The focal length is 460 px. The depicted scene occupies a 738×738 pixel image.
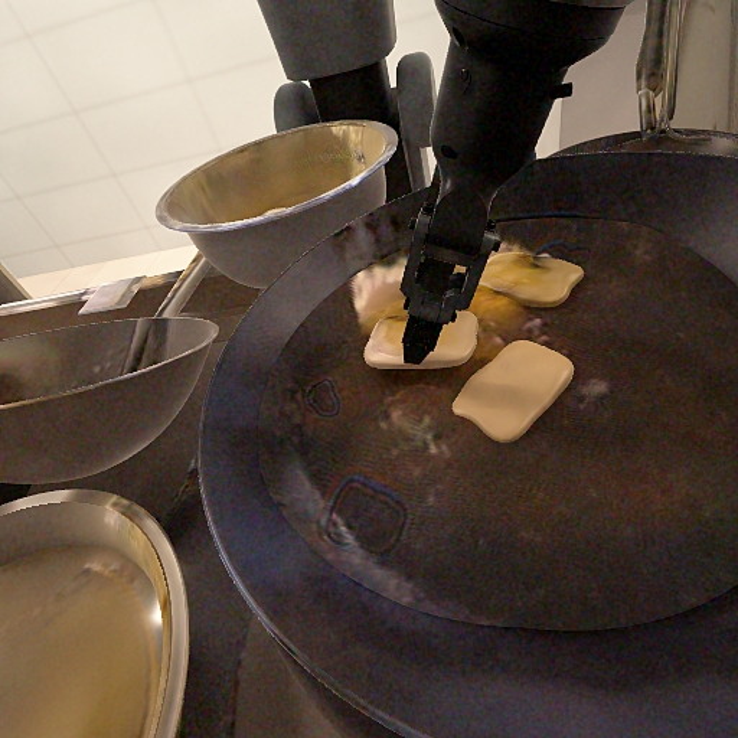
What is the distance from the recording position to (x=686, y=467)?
0.745ft

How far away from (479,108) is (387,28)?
621 mm

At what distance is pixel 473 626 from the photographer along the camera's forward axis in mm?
197

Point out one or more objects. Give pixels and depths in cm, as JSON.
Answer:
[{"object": "cream slab", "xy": [529, 381], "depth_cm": 27.9}, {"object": "pale yellow slab", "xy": [528, 280], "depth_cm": 34.4}, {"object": "metal utensil", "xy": [649, 68], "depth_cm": 53.0}]

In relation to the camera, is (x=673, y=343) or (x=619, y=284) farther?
(x=619, y=284)

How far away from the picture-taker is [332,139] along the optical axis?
63.1cm

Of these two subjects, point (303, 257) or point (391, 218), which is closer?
point (303, 257)

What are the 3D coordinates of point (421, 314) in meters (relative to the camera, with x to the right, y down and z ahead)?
(0.027, -0.028, 0.239)

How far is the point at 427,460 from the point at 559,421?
79 millimetres

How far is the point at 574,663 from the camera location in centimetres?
17.5

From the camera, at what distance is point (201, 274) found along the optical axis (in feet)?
2.14

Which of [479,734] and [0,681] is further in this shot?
[0,681]

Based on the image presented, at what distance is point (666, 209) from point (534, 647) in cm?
31.0

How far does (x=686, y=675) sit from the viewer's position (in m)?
0.16

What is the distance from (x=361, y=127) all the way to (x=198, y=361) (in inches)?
14.95

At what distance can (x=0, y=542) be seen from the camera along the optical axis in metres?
0.36

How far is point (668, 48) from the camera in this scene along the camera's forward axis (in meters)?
0.52

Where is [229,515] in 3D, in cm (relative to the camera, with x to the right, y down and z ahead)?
(-6.8, 7.2, 22.6)
